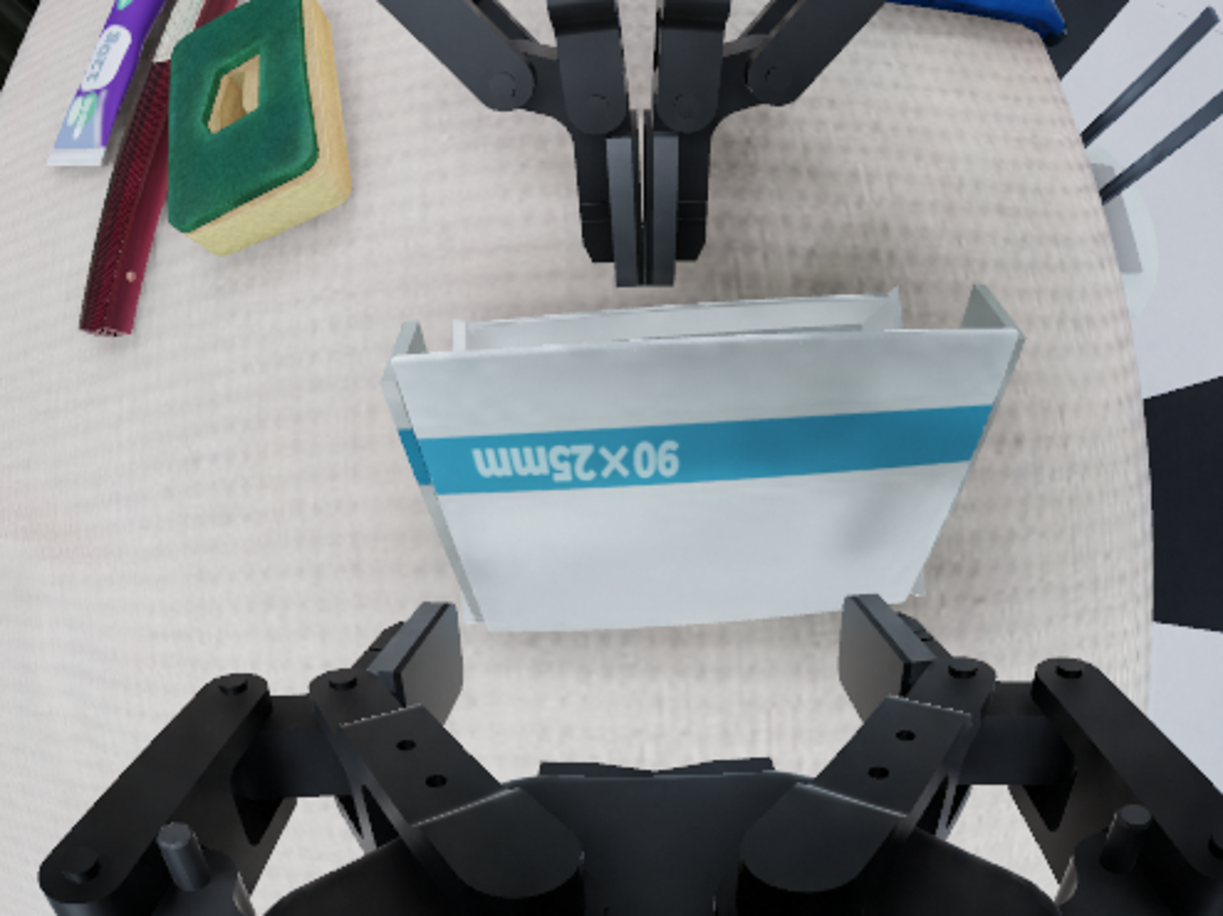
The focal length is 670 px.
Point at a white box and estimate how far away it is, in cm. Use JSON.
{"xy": [845, 441], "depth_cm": 13.2}
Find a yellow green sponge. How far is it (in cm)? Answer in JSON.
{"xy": [271, 179], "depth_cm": 20.9}
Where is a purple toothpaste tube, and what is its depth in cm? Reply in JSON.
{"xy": [117, 38], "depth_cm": 24.1}
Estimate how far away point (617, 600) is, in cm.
16.9
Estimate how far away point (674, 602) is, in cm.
17.1
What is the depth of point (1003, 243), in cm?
22.9
